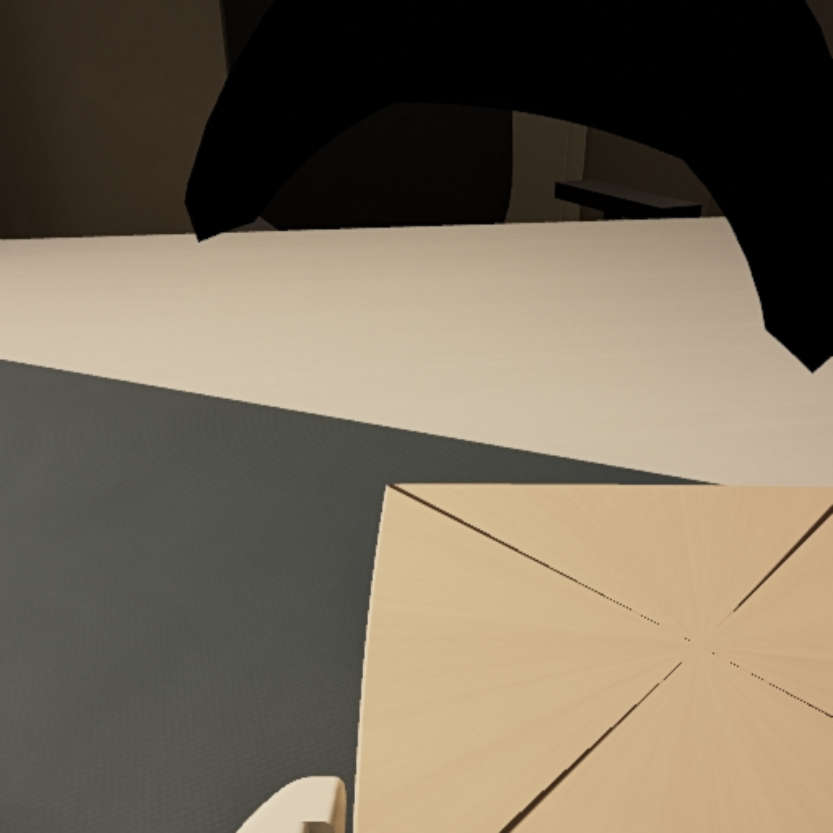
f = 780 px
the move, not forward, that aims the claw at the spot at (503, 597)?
0.000 metres to the left, 0.011 metres up
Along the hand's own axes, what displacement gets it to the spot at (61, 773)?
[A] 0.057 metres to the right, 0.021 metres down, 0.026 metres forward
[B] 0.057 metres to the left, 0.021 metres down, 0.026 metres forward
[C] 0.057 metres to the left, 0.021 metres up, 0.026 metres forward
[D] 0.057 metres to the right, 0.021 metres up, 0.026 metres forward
B
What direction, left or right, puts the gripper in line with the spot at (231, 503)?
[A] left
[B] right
A
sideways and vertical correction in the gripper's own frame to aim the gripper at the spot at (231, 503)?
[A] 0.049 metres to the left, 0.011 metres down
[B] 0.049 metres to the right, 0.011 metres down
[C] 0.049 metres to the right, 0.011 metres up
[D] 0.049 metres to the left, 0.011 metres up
A
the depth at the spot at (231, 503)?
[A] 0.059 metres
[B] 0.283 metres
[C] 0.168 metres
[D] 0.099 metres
C
